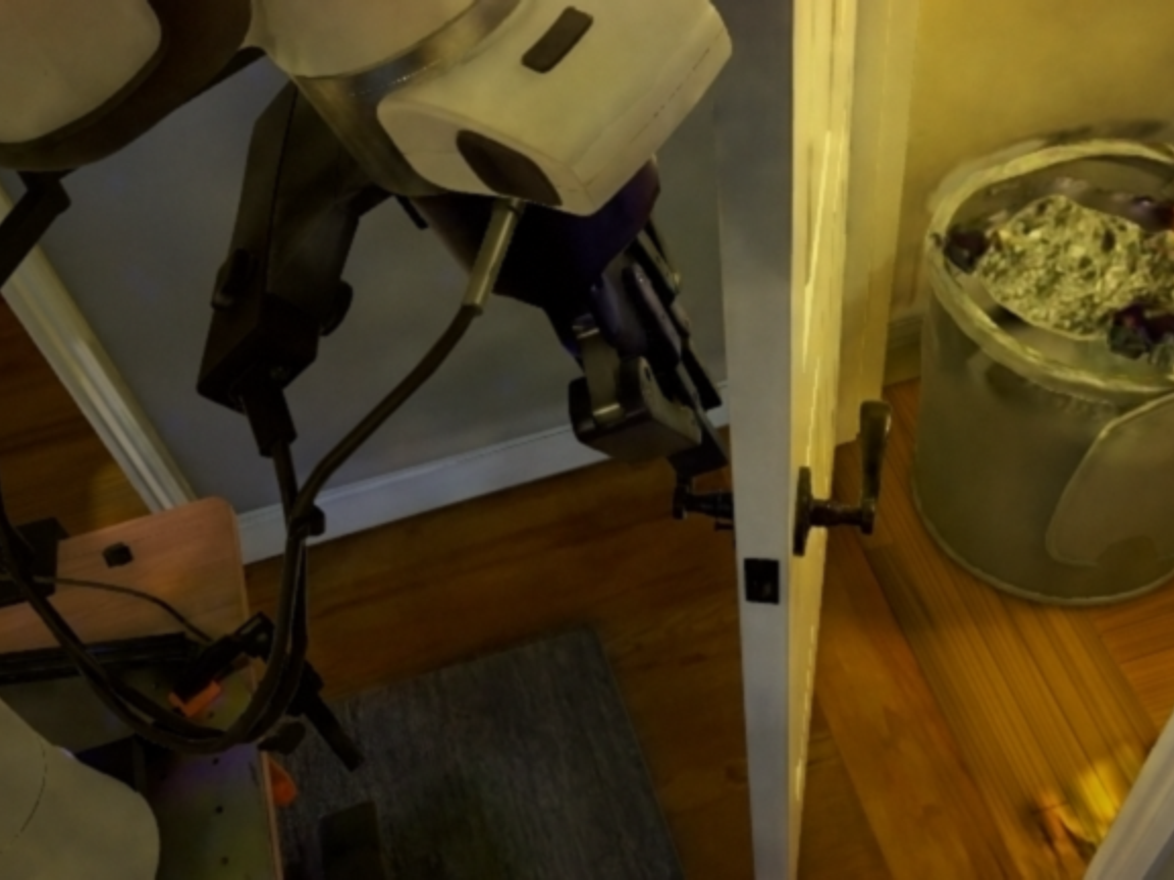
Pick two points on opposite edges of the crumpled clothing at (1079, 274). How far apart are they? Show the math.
True size: about 16.8 cm
Edges: (1061, 333), (1100, 212)
Apparent size = sqrt((1100 - 1061)^2 + (333 - 212)^2) = 127 px
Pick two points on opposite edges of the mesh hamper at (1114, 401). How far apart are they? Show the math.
True size: about 64.6 cm
Edges: (1114, 138), (1114, 602)
Apparent size = 602 - 138 = 464 px
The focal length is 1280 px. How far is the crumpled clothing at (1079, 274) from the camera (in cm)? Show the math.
Depth = focal length * true size / apparent size = 1280 * 16.8 / 127 = 169.3 cm
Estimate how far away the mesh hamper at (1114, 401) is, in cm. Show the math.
Depth = focal length * true size / apparent size = 1280 * 64.6 / 464 = 178.2 cm
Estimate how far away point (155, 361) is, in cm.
168.4
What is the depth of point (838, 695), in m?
1.80
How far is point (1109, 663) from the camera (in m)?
1.79
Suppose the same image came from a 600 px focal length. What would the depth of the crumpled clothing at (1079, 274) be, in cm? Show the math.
Depth = focal length * true size / apparent size = 600 * 16.8 / 127 = 79.4 cm
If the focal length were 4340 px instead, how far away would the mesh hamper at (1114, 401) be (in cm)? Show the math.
Depth = focal length * true size / apparent size = 4340 * 64.6 / 464 = 604.2 cm
